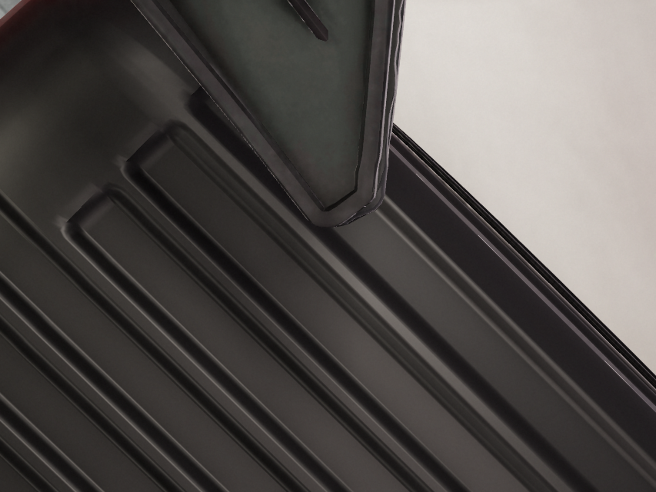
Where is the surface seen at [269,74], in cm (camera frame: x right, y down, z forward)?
(-1.1, -3.2, 30.3)

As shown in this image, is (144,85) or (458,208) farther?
(458,208)

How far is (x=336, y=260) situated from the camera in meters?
0.371

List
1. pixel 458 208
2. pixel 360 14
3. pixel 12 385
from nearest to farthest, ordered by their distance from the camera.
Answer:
pixel 360 14, pixel 12 385, pixel 458 208

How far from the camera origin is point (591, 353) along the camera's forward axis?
0.389m

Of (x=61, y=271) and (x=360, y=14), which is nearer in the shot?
(x=360, y=14)

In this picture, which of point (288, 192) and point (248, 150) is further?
point (248, 150)

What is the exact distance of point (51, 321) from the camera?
36.8cm

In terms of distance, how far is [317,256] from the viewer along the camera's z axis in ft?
1.214

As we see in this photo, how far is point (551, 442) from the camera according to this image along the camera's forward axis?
1.242ft

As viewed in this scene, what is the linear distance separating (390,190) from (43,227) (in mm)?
80

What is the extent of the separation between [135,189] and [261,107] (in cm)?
7.1

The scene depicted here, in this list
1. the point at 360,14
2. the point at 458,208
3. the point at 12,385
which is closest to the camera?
the point at 360,14

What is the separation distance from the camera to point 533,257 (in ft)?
1.579

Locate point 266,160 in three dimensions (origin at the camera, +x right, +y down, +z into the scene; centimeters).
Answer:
(-1.1, -1.6, 30.2)

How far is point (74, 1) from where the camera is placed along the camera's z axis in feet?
1.235

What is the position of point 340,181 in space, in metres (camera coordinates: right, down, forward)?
(0.002, -0.012, 0.304)

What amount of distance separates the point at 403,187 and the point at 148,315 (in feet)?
0.220

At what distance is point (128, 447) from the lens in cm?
36.8

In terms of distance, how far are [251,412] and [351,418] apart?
0.023m

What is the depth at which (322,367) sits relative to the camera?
370mm

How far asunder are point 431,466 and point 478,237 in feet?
0.184

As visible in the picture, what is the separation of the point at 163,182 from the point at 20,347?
0.162ft
